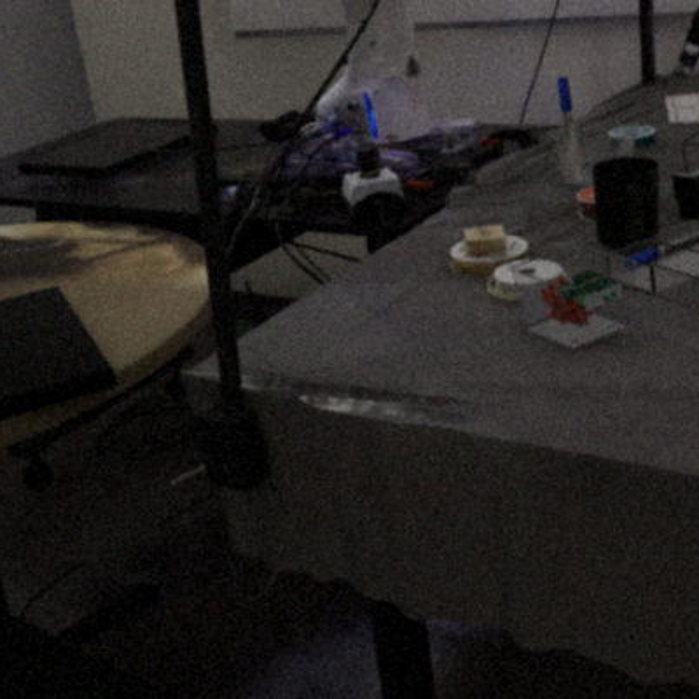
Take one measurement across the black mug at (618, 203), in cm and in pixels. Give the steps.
Actual size ~ 7.8 cm
Edges: (594, 203), (658, 203)
Size in pixels = 658 - 594 = 64 px
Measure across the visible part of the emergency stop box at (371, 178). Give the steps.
Actual size ~ 8.3 cm
Edges: (342, 184), (396, 174)
Size in pixels = sqrt((396 - 342)**2 + (184 - 174)**2) = 55 px
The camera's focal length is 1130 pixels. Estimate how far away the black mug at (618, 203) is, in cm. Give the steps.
Depth = focal length * actual size / size in pixels = 1130 * 7.8 / 64 = 137.7 cm
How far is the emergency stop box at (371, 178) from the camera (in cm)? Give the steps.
Depth = focal length * actual size / size in pixels = 1130 * 8.3 / 55 = 170.5 cm
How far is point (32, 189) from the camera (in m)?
2.157
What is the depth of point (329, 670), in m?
1.871
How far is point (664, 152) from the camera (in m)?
1.835
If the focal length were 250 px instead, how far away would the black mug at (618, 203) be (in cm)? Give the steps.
Depth = focal length * actual size / size in pixels = 250 * 7.8 / 64 = 30.5 cm
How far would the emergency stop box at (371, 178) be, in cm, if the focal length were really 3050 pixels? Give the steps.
Depth = focal length * actual size / size in pixels = 3050 * 8.3 / 55 = 460.3 cm
